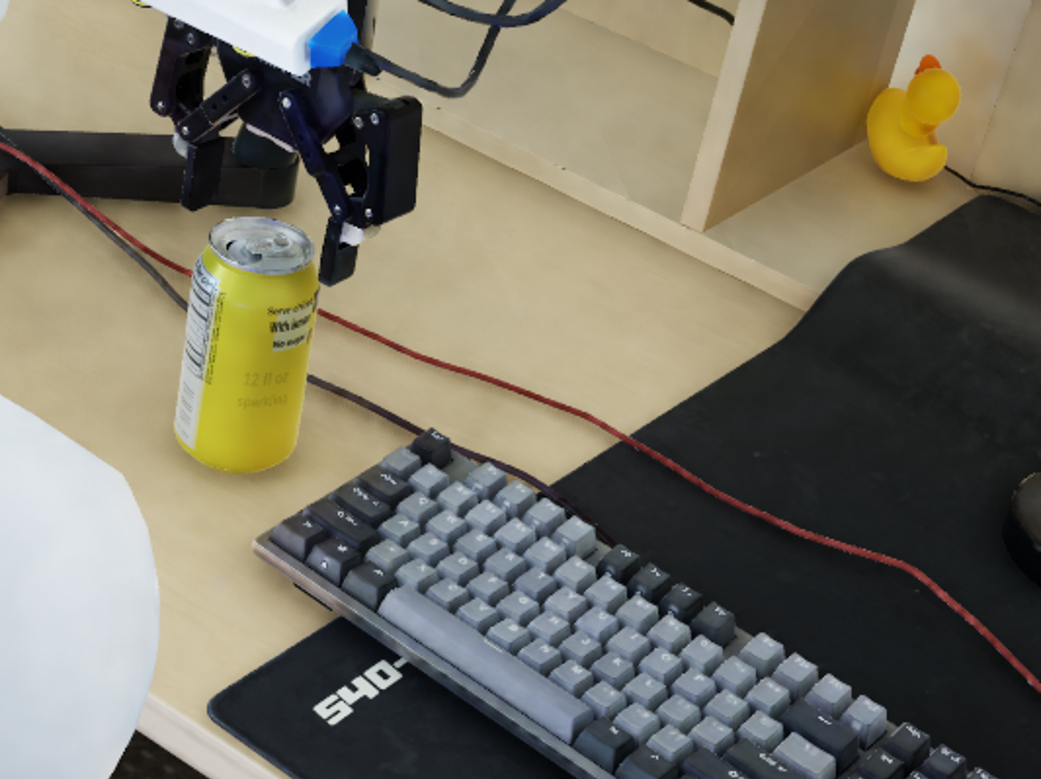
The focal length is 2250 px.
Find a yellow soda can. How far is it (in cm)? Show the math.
Pixel: (223, 393)
Opposite edges: (227, 472), (266, 218)
Apparent size = sqrt((266 - 227)^2 + (472 - 218)^2) = 257 px
Real size ≈ 13.3 cm
Depth = focal length * real size / apparent size = 2250 * 13.3 / 257 = 116.4 cm
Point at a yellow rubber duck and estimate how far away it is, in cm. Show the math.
Pixel: (909, 147)
Opposite edges: (897, 177), (926, 54)
Apparent size = sqrt((926 - 897)^2 + (177 - 54)^2) = 126 px
Real size ≈ 8.7 cm
Depth = focal length * real size / apparent size = 2250 * 8.7 / 126 = 155.4 cm
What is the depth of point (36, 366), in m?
1.235
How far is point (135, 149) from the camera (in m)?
1.412
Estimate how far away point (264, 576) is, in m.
1.113
